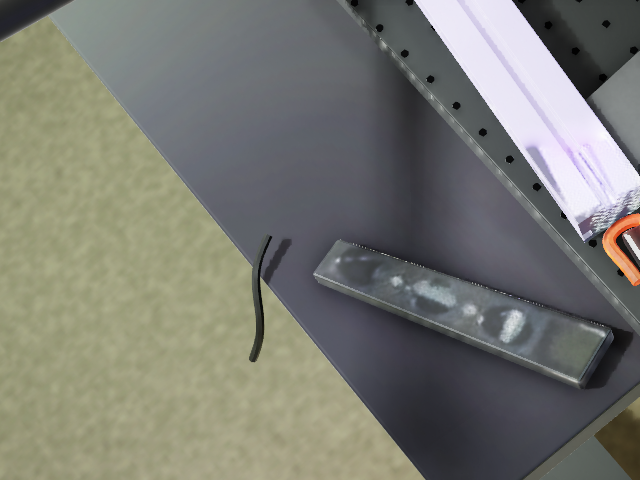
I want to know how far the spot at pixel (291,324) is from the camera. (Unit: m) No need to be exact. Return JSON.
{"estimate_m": 2.1}
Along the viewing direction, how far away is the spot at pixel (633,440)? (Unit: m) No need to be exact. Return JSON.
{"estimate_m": 2.0}
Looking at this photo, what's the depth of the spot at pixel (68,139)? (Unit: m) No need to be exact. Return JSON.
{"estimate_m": 2.3}
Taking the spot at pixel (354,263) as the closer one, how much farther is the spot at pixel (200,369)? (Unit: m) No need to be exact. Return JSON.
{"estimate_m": 0.8}
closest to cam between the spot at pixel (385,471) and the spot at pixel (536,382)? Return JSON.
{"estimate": "spot at pixel (536,382)"}
